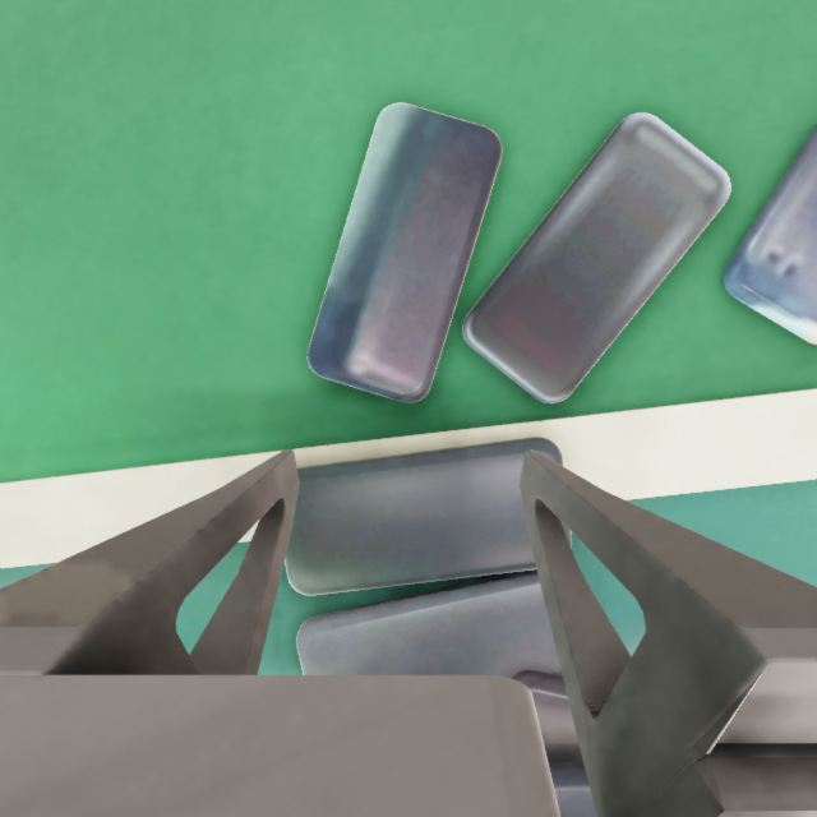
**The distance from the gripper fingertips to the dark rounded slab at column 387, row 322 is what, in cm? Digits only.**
6.8

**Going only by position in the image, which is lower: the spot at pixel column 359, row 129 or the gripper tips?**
The gripper tips.

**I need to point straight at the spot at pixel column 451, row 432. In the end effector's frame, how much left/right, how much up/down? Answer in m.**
0.018 to the right, 0.016 down

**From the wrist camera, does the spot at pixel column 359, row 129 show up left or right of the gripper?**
left

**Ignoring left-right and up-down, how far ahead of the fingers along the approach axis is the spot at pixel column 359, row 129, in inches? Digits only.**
4.4

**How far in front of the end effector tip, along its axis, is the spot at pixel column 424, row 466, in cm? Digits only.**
2.8

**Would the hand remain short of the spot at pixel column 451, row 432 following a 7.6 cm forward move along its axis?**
No.

